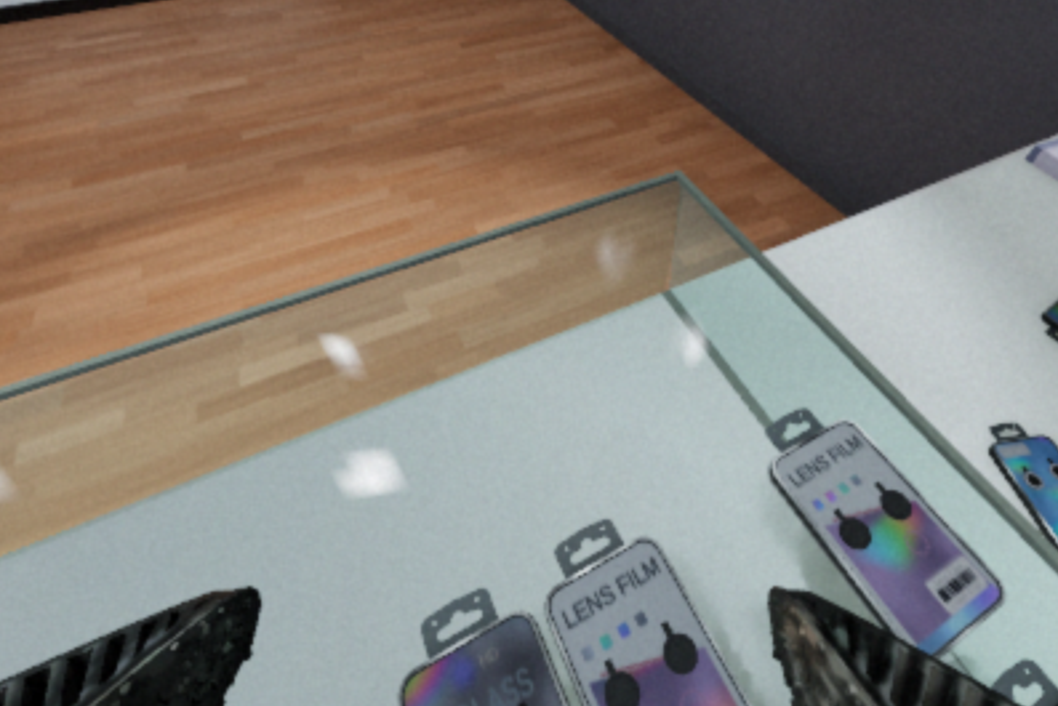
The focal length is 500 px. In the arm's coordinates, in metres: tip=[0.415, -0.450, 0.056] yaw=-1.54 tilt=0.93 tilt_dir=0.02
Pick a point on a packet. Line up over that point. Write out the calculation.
Packet: pixel (494, 696)
Going straight down, the gripper lands at: (556, 624)
Error right in the image ≈ -0.022 m
Error up in the image ≈ -0.022 m
Image right, in the arm's axes = (cos(yaw), sin(yaw)) = (cos(-1.54), sin(-1.54)) = (0.031, -1.000)
Image up, in the arm's axes = (-sin(yaw), cos(yaw)) = (1.000, 0.031)
Move = error right * image right + error up * image up = -0.022 * (0.031, -1.000) + (-0.022) * (1.000, 0.031) = (-0.023, 0.021) m
Target = tip + move = (0.415, -0.450) + (-0.023, 0.021) = (0.392, -0.429) m
Length of the move = sqrt((-0.023)^2 + 0.021^2) = 0.031 m
Lined up already (within 0.02 m)? 0.031 >= 0.02, so no
